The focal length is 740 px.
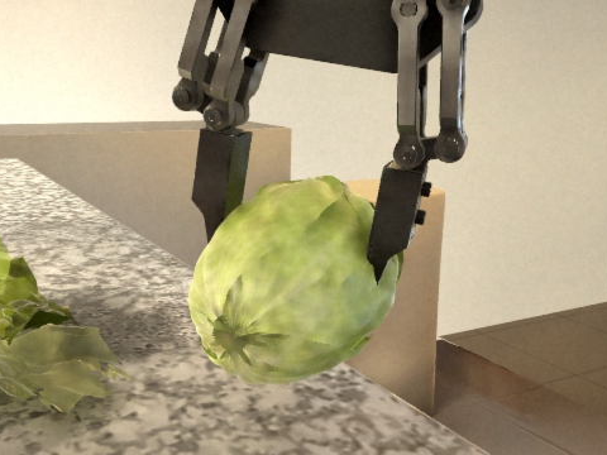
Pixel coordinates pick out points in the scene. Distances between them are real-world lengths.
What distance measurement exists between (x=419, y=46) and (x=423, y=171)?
0.042 metres

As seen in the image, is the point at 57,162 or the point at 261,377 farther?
the point at 57,162

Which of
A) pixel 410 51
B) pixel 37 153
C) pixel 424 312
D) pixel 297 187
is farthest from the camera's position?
pixel 424 312

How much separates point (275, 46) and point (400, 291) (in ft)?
6.138

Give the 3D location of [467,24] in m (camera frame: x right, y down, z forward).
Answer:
(0.051, -0.063, 0.232)

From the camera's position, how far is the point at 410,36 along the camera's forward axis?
0.747 feet

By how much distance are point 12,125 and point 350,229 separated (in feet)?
6.011

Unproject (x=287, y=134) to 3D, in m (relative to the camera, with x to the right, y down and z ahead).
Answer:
(-0.044, -0.256, 2.030)

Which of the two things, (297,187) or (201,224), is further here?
(201,224)

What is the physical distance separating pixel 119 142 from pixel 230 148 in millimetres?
1599

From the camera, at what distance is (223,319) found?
0.758ft

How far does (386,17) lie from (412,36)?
1.3 cm

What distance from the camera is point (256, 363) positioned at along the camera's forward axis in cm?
23.2

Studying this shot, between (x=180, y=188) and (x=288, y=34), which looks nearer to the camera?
(x=288, y=34)

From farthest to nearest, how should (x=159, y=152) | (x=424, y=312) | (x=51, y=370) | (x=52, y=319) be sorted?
1. (x=424, y=312)
2. (x=159, y=152)
3. (x=52, y=319)
4. (x=51, y=370)

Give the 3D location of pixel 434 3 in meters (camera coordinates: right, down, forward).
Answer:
(0.040, -0.069, 0.230)

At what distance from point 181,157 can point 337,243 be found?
1677 millimetres

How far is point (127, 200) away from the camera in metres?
1.829

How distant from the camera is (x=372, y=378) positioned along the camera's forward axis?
2.074 m

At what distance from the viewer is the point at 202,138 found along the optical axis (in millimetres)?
260

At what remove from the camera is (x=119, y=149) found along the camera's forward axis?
5.884 ft

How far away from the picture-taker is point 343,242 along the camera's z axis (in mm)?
250

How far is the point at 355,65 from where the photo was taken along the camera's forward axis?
24.0 centimetres
